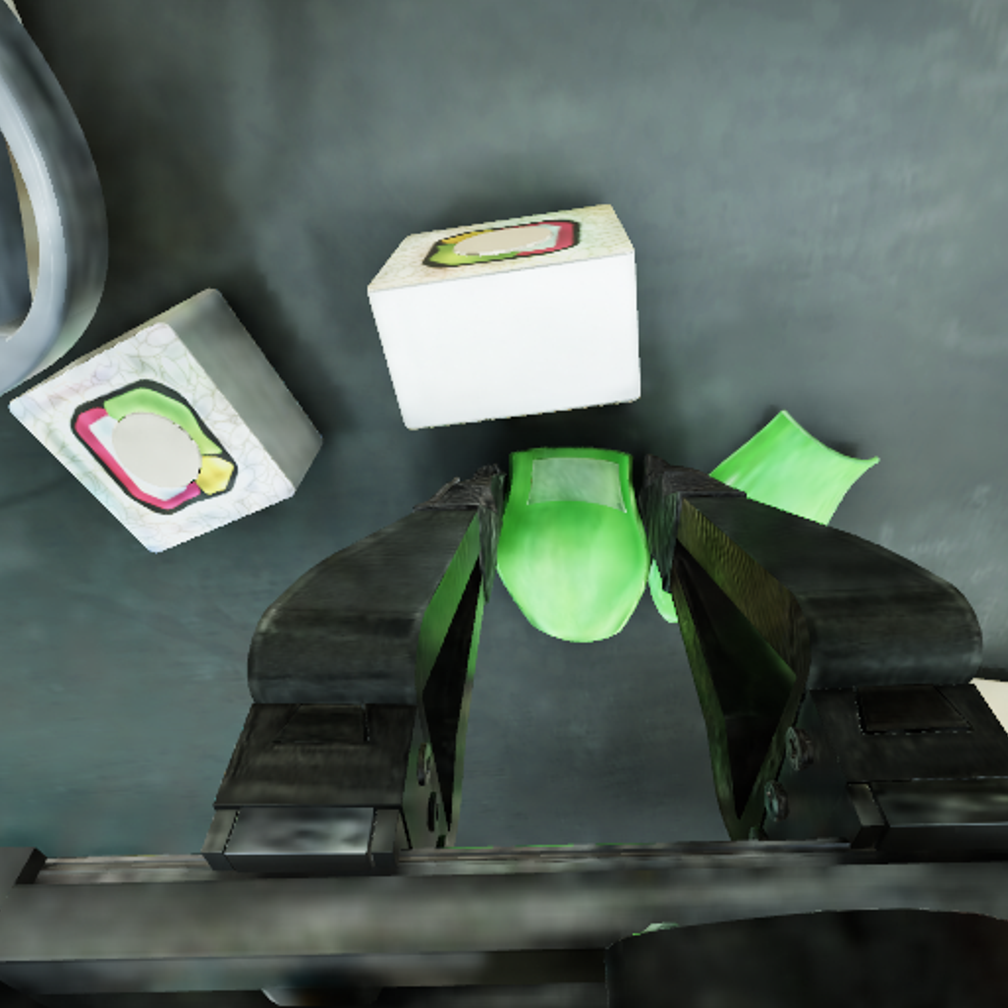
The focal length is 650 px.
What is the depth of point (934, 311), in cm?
12.6
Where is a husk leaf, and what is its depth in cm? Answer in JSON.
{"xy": [580, 560], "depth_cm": 16.0}
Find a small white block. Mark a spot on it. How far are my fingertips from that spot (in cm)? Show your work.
Where the fingertips would meet: at (573, 474), depth ≈ 14.6 cm
Small white block: at (525, 293), depth ≈ 8.9 cm
Ahead = object depth − fingertip depth = 8.9 − 14.6 = -5.7 cm
Right of the fingertips ≈ -1.0 cm
Down from the fingertips ≈ -1.8 cm
Distance = √(ahead² + right² + down²) = √((-5.7)² + (-1.0)² + (-1.8)²) = 6.1 cm
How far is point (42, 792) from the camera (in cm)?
22.7
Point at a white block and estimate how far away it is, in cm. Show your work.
Pixel: (217, 452)
Opposite edges: (88, 490), (272, 368)
Apparent size = √((272 − 88)² + (490 − 368)²) = 221 px
True size ≈ 4.2 cm
Distance = focal length × true size / apparent size = 650 × 4.2 / 221 = 12.4 cm
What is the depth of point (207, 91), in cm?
10.6
